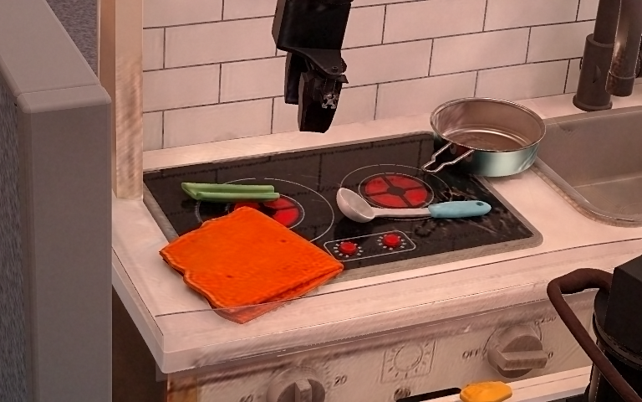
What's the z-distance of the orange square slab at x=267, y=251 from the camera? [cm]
approx. 109.6cm
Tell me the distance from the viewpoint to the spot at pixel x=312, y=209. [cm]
approx. 116.8cm
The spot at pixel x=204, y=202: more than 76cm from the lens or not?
yes
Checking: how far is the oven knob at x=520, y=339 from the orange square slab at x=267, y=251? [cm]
approx. 20.4cm
